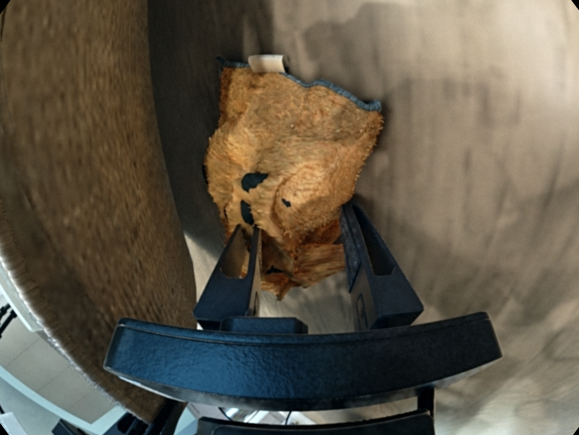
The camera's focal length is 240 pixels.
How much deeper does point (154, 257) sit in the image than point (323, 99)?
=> About 46 mm
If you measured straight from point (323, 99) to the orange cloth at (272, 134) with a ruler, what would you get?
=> About 28 mm
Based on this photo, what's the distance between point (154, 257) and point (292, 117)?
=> About 123 mm
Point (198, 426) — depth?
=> About 38 mm
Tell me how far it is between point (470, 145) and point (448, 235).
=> About 46 mm
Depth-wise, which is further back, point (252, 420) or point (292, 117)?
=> Point (252, 420)
